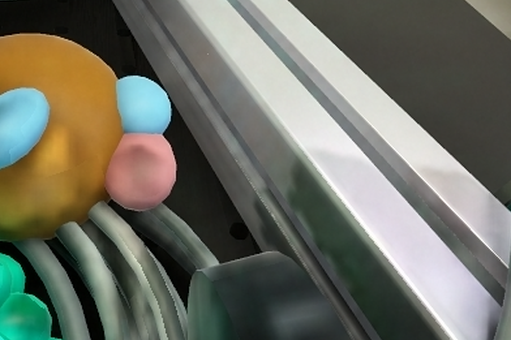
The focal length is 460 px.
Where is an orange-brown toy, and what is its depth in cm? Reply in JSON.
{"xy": [22, 145], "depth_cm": 8.5}
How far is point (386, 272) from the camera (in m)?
0.09
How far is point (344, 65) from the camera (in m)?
0.14
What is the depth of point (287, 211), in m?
0.13
